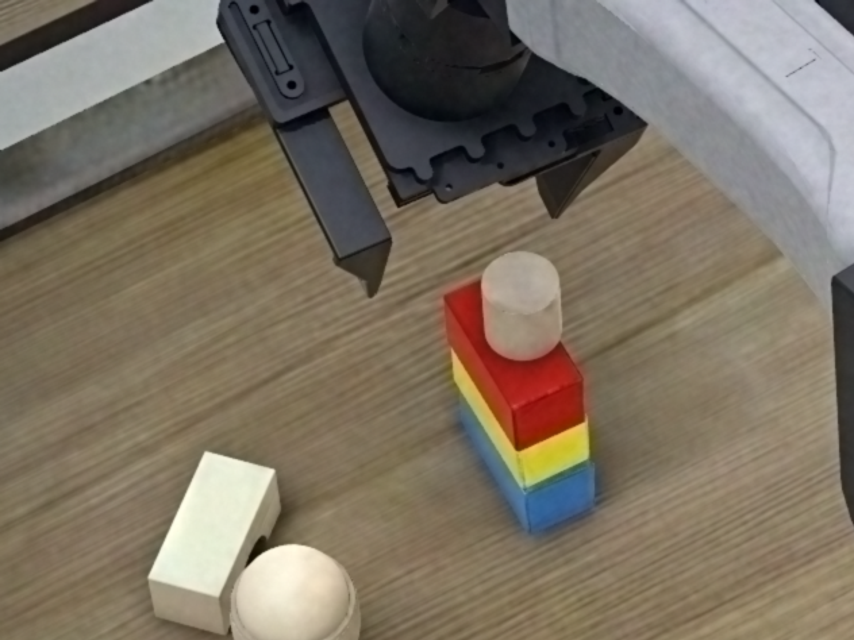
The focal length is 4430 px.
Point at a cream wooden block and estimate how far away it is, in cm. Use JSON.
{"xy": [234, 513], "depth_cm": 170.0}
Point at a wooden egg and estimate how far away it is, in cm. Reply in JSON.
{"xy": [315, 593], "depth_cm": 162.7}
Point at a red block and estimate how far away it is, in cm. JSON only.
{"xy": [503, 384], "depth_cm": 165.9}
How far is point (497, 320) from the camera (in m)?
1.647
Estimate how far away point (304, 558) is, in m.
1.632
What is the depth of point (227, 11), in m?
1.535
